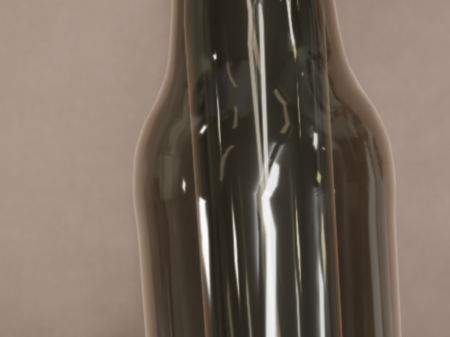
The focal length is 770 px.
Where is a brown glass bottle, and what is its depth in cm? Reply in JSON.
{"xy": [264, 168], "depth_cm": 12.9}
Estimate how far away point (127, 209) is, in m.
0.184
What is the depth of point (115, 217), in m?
0.184
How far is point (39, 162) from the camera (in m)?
0.184
